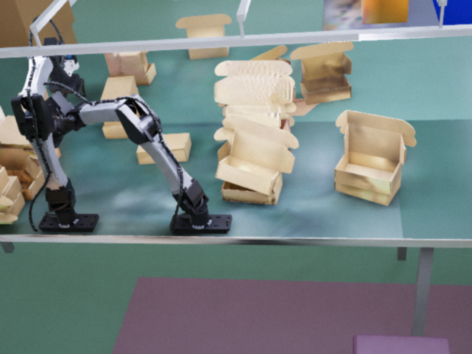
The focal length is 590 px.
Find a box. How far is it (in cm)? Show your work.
Pixel: (254, 94)
Edge pixels: (214, 94), (292, 94)
Size in the image = 292 - 214 = 78 px
Actual size ≈ 27.0 cm
Depth = focal length · actual size / size in the image = 590 · 27.0 / 78 = 204.2 cm
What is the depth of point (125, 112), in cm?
172.5
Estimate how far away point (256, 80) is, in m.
2.050
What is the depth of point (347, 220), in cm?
189.1
